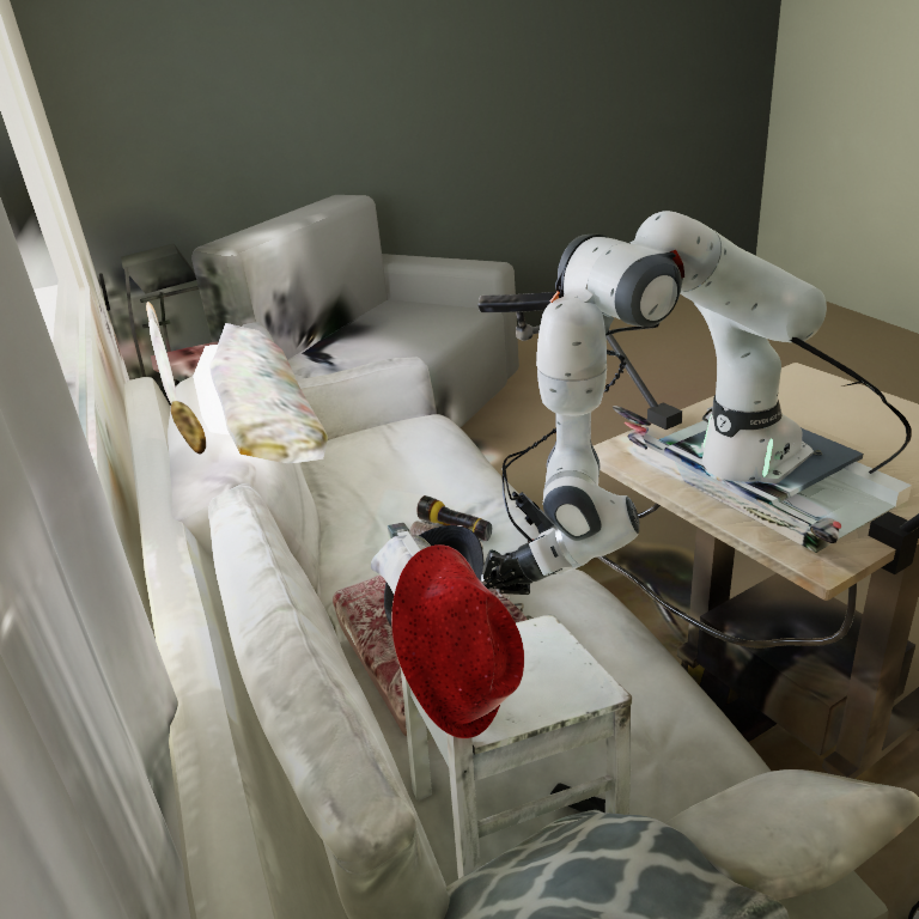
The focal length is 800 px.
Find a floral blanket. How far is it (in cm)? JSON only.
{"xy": [233, 399], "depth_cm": 186.8}
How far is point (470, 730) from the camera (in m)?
1.092
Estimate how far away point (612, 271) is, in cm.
117.6
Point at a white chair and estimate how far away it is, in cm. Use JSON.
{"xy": [549, 686], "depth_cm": 125.0}
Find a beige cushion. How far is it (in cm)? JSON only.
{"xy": [784, 845], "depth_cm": 102.0}
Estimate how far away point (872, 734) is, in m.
1.765
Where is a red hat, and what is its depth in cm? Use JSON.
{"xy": [438, 631], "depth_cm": 101.6}
